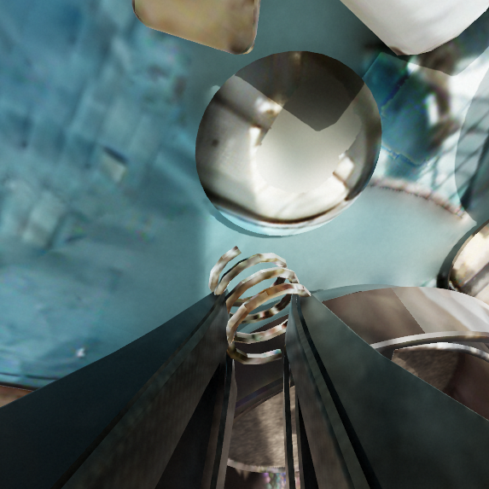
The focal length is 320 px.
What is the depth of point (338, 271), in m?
0.15
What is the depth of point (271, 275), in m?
0.07
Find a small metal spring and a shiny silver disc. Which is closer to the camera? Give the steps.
Small metal spring: at (276, 272), depth ≈ 6.6 cm
Shiny silver disc: at (292, 177), depth ≈ 11.7 cm
Compare the depths: 6.6 < 11.7
Closer: small metal spring
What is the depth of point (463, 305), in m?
0.12
